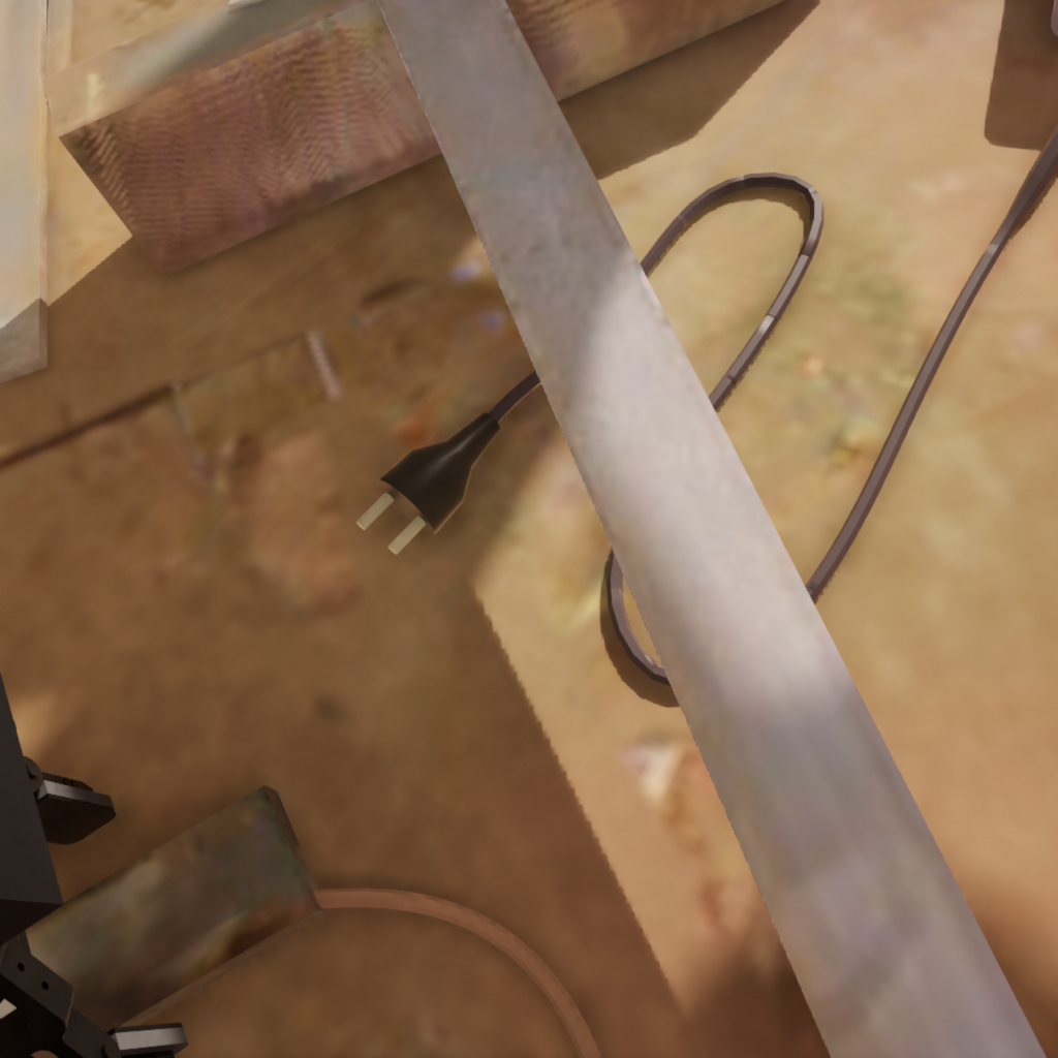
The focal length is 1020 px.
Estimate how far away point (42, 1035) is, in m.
0.273
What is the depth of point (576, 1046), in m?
0.321
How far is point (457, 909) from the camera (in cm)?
34.6
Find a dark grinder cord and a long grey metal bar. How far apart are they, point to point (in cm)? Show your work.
Dark grinder cord: at (433, 479), depth ≈ 40.0 cm
Long grey metal bar: at (785, 740), depth ≈ 28.7 cm
Difference across the image ≈ 13.5 cm
Depth difference = 40.0 − 28.7 = 11.3 cm
Distance = √(difference across the image² + depth difference²) = √(13.5² + 11.3²) = 17.6 cm
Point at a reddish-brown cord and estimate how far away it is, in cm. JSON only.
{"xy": [548, 988], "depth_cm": 32.9}
